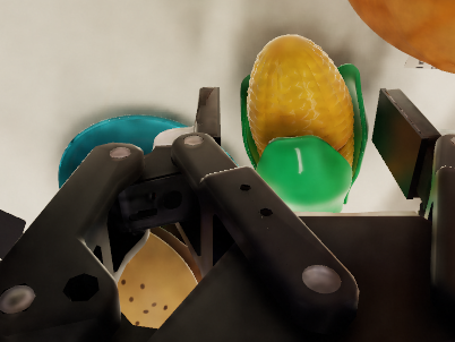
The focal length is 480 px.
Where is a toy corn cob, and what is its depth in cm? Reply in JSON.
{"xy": [288, 134], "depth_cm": 15.6}
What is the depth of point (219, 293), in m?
0.082
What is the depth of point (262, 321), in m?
0.076
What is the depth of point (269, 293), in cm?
8.2
